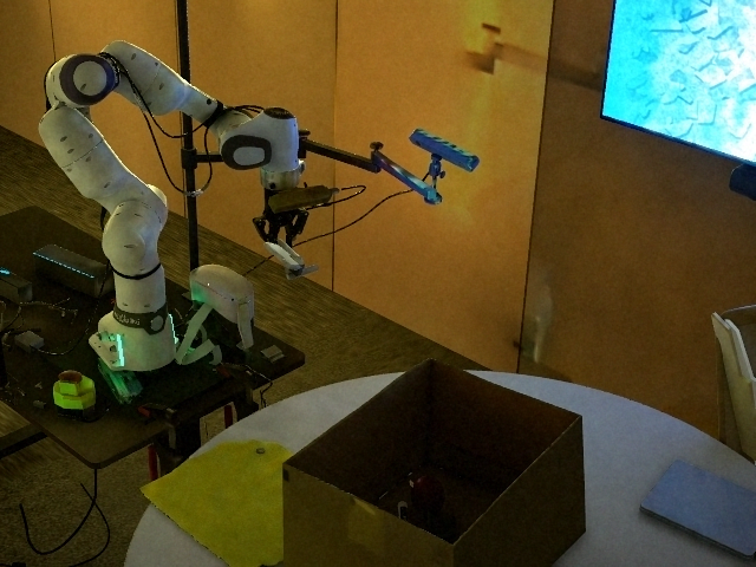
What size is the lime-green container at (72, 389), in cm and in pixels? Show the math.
True span ≈ 10.2 cm
Edges: (74, 370), (74, 416)
Apparent span = 416 - 370 = 46 px
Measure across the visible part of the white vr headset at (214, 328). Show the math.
True span ≈ 23.2 cm
Edges: (214, 264), (214, 365)
Apparent span = 365 - 264 = 101 px
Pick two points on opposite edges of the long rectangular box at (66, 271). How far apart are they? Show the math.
True span ≈ 8.8 cm
Edges: (62, 283), (74, 252)
Apparent span = sqrt((74 - 62)^2 + (283 - 252)^2) = 33 px
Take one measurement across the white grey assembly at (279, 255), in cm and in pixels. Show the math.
True span ≈ 12.0 cm
Edges: (263, 244), (305, 274)
Apparent span = sqrt((305 - 263)^2 + (274 - 244)^2) = 52 px
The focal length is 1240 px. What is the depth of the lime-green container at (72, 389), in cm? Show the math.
Distance from the camera = focal length * true span / apparent span = 1240 * 10.2 / 46 = 275.0 cm
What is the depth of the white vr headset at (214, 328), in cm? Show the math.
Distance from the camera = focal length * true span / apparent span = 1240 * 23.2 / 101 = 284.8 cm
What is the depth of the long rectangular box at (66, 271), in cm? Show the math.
Distance from the camera = focal length * true span / apparent span = 1240 * 8.8 / 33 = 330.7 cm
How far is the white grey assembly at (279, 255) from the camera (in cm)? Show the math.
Distance from the camera = focal length * true span / apparent span = 1240 * 12.0 / 52 = 286.2 cm
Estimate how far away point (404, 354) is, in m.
4.385
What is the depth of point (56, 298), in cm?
317.8
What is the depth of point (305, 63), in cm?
444.4
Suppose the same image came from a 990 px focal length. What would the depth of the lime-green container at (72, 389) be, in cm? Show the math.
Distance from the camera = focal length * true span / apparent span = 990 * 10.2 / 46 = 219.5 cm
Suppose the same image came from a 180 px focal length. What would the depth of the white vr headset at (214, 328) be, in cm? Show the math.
Distance from the camera = focal length * true span / apparent span = 180 * 23.2 / 101 = 41.3 cm
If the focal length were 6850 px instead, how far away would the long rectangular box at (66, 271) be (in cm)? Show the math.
Distance from the camera = focal length * true span / apparent span = 6850 * 8.8 / 33 = 1826.7 cm
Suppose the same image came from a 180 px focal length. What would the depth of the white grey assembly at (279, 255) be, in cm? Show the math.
Distance from the camera = focal length * true span / apparent span = 180 * 12.0 / 52 = 41.5 cm
